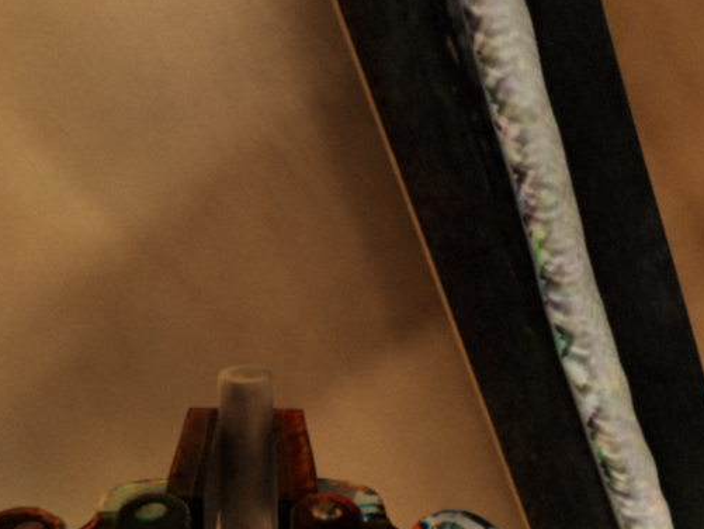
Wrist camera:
Which way and how far, on each of its three axes, should the hand travel to reach the white strip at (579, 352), in cm? Answer: 9.5 cm right, then 0.5 cm up, then 4.7 cm forward
